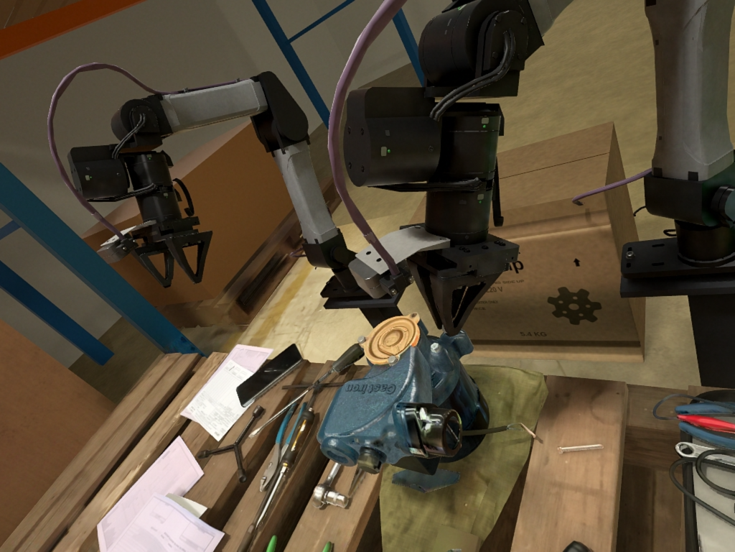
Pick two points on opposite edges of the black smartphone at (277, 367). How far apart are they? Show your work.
Physical span ≈ 16.4 cm
Opposite edges: (238, 398), (299, 351)
Span in pixels = √((299 - 238)² + (398 - 351)²) = 77 px
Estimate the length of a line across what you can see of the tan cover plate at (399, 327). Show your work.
Physical span ≈ 8.2 cm
Opposite edges: (369, 360), (418, 314)
Span in pixels = √((418 - 369)² + (360 - 314)²) = 67 px
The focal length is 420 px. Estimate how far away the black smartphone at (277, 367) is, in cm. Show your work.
Distance from the camera = focal length · physical span / span in pixels = 420 · 16.4 / 77 = 89.5 cm
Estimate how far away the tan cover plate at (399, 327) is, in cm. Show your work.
Distance from the camera = focal length · physical span / span in pixels = 420 · 8.2 / 67 = 51.4 cm
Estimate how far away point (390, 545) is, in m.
0.525
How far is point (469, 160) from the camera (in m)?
0.337
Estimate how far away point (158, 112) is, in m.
0.632
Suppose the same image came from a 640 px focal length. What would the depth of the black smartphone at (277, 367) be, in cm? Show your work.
Distance from the camera = focal length · physical span / span in pixels = 640 · 16.4 / 77 = 136.3 cm
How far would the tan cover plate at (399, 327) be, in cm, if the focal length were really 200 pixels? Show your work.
Distance from the camera = focal length · physical span / span in pixels = 200 · 8.2 / 67 = 24.5 cm
